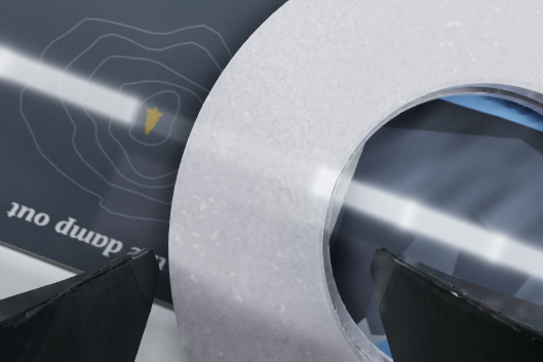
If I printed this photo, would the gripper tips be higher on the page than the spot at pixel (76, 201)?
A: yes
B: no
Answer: B: no
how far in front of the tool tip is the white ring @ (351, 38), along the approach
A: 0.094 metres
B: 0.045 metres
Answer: B: 0.045 metres
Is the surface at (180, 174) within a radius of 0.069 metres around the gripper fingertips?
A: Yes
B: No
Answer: A: Yes
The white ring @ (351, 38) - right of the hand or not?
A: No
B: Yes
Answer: B: Yes
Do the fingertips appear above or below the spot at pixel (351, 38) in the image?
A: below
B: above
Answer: A: below
